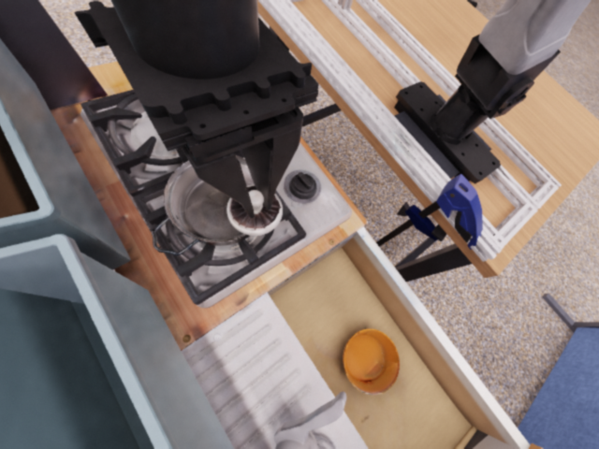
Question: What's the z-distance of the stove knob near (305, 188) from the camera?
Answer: About 30.5 cm.

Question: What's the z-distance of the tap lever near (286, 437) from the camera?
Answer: About 19.3 cm.

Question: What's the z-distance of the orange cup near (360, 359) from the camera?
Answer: About 35.0 cm.

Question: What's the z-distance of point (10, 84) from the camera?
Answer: About 18.9 cm.

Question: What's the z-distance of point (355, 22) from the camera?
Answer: About 46.5 cm.

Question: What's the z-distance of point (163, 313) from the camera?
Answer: About 25.9 cm.

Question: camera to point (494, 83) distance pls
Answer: About 26.4 cm.

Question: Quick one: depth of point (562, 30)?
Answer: About 21.4 cm.

